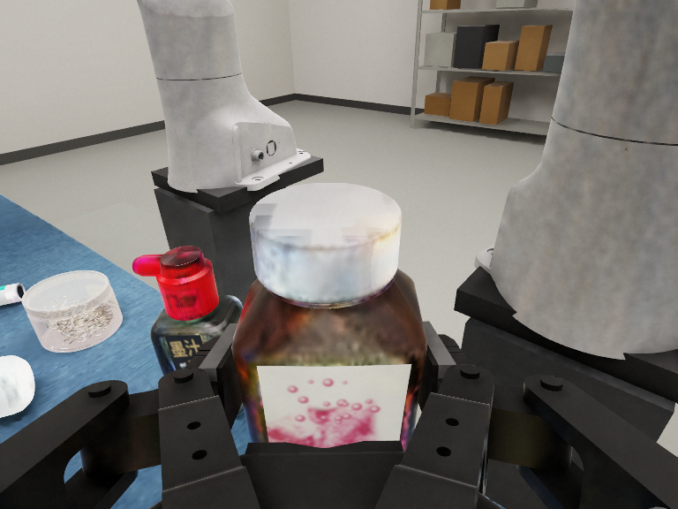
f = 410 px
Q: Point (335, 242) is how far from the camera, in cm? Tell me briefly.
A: Relative to the camera, point (335, 242) sits at a depth of 9.8 centimetres.
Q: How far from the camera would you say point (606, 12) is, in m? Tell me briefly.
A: Point (606, 12) sits 0.220 metres from the camera.
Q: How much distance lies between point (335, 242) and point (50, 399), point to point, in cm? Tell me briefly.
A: The distance of point (335, 242) from point (50, 399) is about 28.1 centimetres.
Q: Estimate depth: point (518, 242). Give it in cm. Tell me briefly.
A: From the lens, point (518, 242) is about 31.5 centimetres away.
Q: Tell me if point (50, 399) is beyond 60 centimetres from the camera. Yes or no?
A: No.
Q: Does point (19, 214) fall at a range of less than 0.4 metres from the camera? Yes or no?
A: No.
